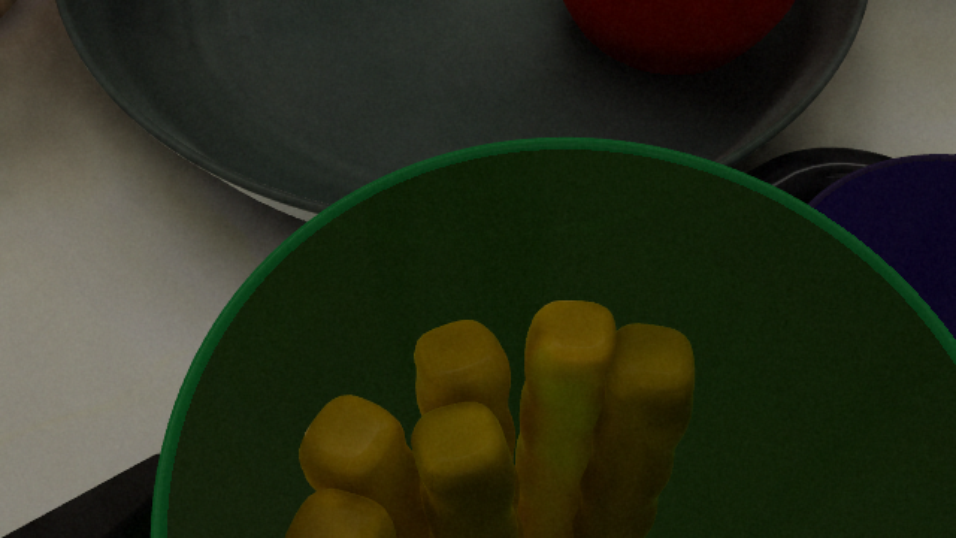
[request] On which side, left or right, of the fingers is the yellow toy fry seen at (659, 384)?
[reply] right
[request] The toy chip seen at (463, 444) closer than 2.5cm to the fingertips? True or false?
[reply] true
